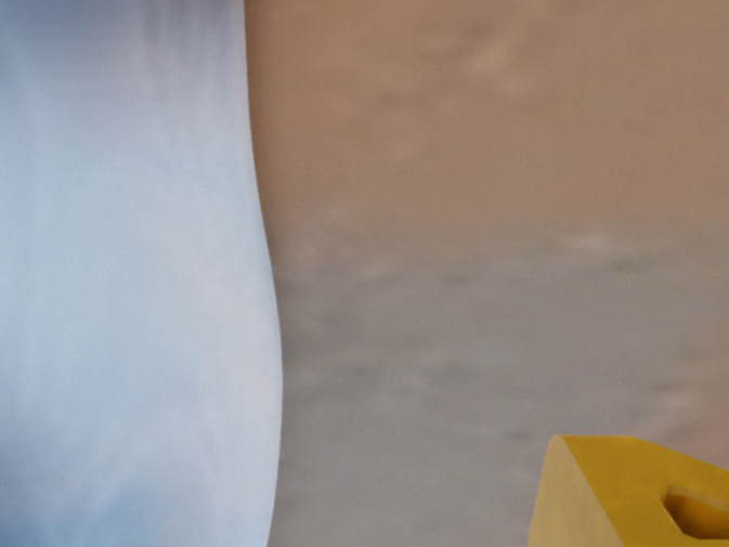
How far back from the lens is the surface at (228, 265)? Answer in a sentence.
I'd say 135 mm.
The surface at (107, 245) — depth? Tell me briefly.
Roughly 132 mm.
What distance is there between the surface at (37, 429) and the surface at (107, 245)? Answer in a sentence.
The distance is about 26 mm.
